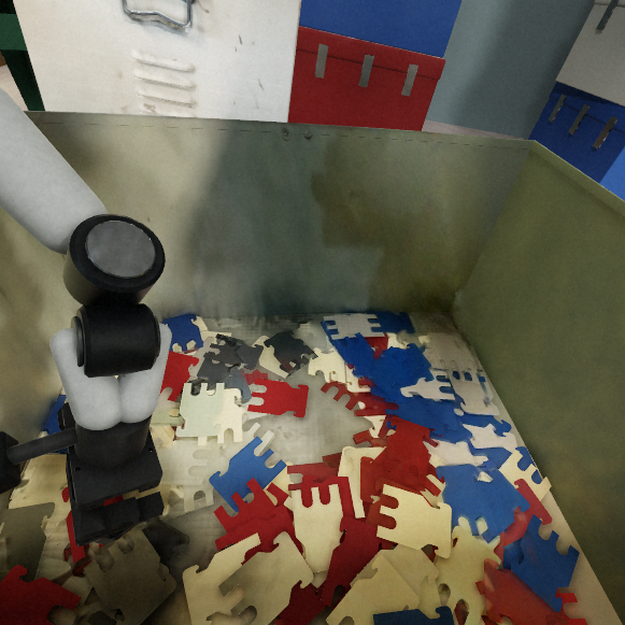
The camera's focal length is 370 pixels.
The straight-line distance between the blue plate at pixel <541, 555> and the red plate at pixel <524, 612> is 6.5 cm.
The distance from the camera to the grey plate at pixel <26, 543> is 38.1 cm.
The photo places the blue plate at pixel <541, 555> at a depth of 40.4 cm.
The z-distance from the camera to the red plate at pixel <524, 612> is 36.5 cm.
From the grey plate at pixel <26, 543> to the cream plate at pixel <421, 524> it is 41.1 cm.
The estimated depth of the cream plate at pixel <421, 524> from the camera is 40.8 cm.
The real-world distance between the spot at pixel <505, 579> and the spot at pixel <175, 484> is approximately 37.2 cm.
